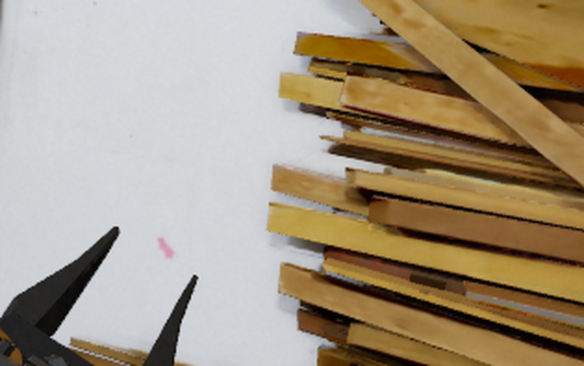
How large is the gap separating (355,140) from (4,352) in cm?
28.1

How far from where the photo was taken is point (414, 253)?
497 millimetres

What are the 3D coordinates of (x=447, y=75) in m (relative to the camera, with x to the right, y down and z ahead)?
(0.101, -0.071, 0.460)

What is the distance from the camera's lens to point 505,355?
47.5 cm

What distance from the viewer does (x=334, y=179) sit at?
53.5cm

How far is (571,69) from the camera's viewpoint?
43.9 centimetres

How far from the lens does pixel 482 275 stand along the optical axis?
0.482m

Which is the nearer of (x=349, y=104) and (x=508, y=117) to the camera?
(x=508, y=117)

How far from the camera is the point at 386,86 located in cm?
49.4

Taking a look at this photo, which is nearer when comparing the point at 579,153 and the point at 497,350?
the point at 579,153

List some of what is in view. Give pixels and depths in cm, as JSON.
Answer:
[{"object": "wooden board", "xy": [557, 38], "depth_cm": 44.0}]

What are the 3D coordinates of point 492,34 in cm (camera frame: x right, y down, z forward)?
(12.7, -9.6, 45.2)

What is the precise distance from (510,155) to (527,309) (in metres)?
0.101

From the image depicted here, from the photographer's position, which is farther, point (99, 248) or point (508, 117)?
point (508, 117)

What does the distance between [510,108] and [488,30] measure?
0.170 feet

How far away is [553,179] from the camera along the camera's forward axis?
48.1 cm

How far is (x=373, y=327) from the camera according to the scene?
51.0 centimetres

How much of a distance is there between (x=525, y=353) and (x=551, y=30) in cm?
20.5
